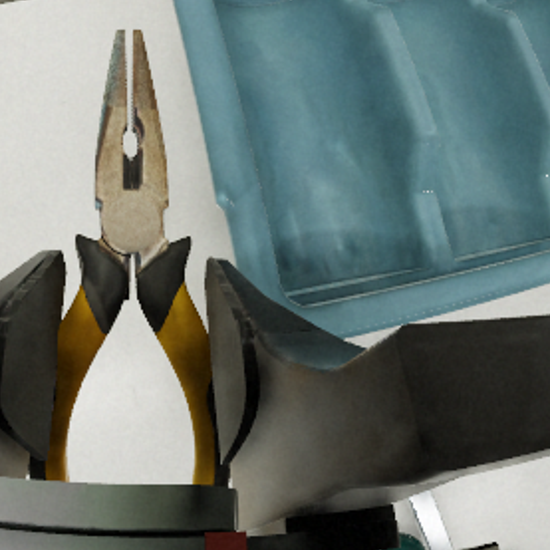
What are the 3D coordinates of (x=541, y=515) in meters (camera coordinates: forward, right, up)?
(0.378, 0.237, -0.202)

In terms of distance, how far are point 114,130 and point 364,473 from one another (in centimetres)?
12.1

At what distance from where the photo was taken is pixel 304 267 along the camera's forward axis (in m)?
0.356

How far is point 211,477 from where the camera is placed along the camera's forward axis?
0.485 feet

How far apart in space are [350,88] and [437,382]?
1.175 feet

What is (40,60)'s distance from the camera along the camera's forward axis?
0.340m

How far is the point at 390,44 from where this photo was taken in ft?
1.029

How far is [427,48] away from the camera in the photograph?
413 millimetres

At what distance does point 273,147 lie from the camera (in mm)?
364

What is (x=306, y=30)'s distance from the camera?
1.252 feet

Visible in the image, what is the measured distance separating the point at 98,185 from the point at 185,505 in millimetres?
121

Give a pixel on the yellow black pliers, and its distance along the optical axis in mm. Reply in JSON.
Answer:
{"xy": [181, 330], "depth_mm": 143}

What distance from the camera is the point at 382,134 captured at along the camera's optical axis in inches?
13.68

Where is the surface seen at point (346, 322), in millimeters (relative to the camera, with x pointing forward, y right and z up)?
(259, 36, -24)
